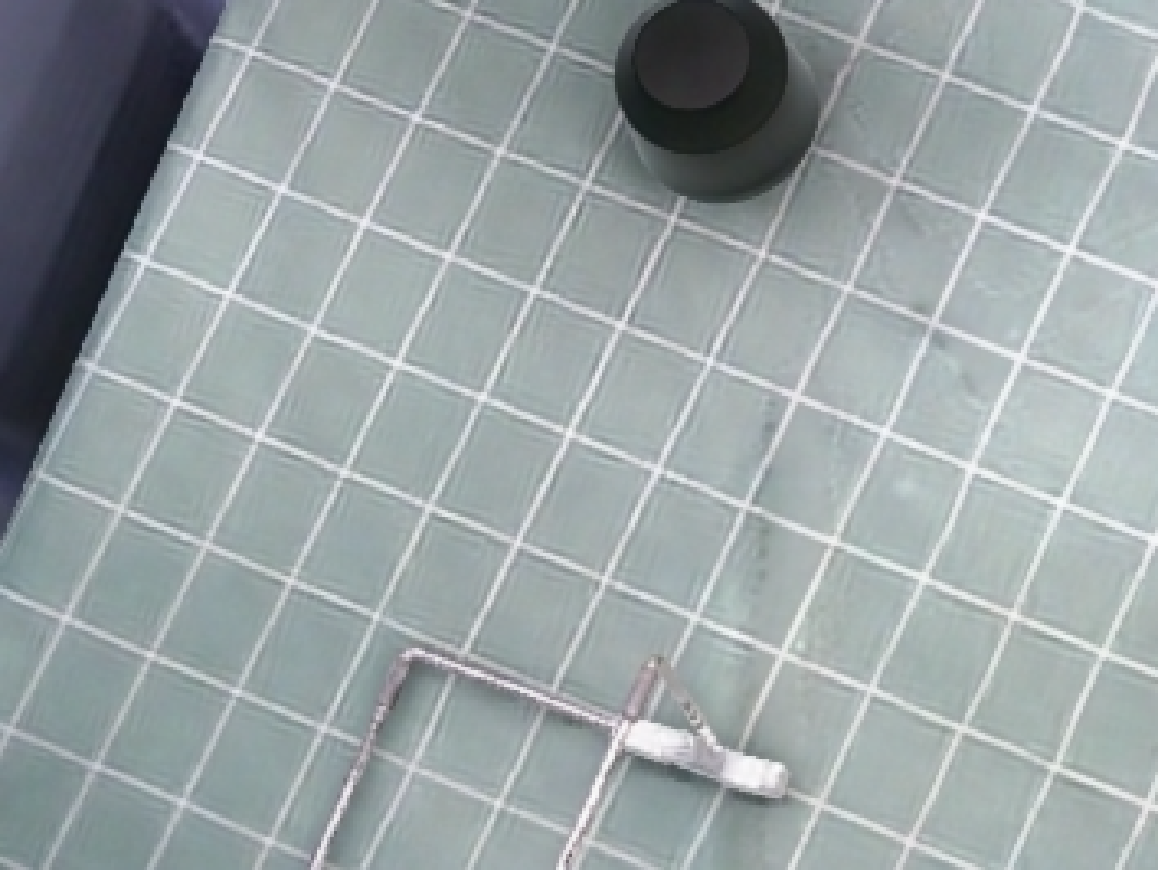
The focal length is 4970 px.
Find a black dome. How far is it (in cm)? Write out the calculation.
Position in the image: (685, 76)
Opposite edges: (631, 137), (798, 54)
Span in pixels = √((798 - 631)² + (137 - 54)²) = 186 px
Actual span ≈ 7.2 cm
Depth = focal length · actual span / span in pixels = 4970 · 7.2 / 186 = 192.4 cm
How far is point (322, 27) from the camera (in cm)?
201.8
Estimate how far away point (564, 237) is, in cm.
197.4
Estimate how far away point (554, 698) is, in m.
1.905
